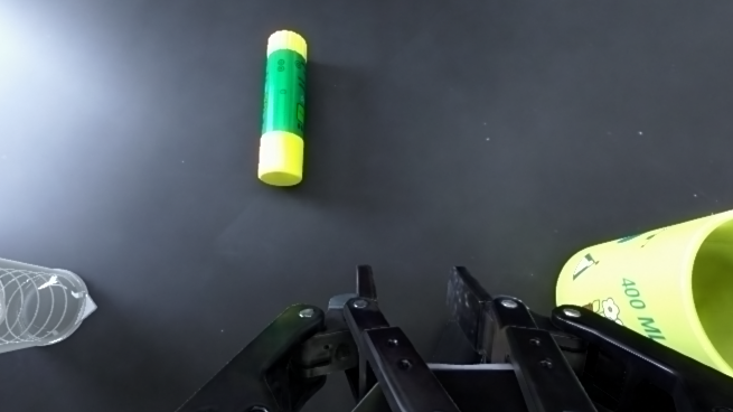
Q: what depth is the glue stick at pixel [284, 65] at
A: 25.2 centimeters
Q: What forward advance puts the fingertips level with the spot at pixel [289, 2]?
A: 18.3 centimeters
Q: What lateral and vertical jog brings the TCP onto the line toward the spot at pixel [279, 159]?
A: 7.6 centimeters left; 5.4 centimeters up
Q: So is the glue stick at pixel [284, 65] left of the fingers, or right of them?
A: left
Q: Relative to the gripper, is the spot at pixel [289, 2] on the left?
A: yes
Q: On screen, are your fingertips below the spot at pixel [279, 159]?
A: yes
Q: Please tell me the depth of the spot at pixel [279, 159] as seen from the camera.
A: 23.2 centimeters
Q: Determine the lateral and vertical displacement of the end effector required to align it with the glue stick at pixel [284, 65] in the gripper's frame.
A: 7.6 centimeters left; 11.9 centimeters up
